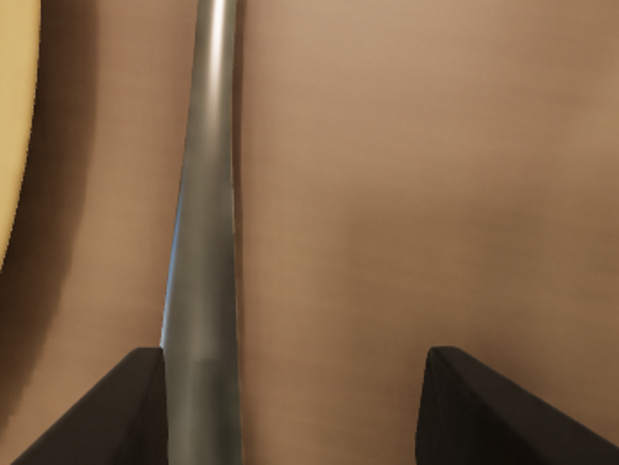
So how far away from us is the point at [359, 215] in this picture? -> The camera is separated from the point at [359, 215] by 11.1 centimetres.
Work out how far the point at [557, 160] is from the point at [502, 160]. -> Measured point to point, the point at [557, 160] and the point at [502, 160] are 0.7 centimetres apart.
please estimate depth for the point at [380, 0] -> The picture puts the point at [380, 0] at a depth of 10.9 centimetres.
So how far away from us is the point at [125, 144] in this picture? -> Looking through the camera, the point at [125, 144] is about 11.2 centimetres away.
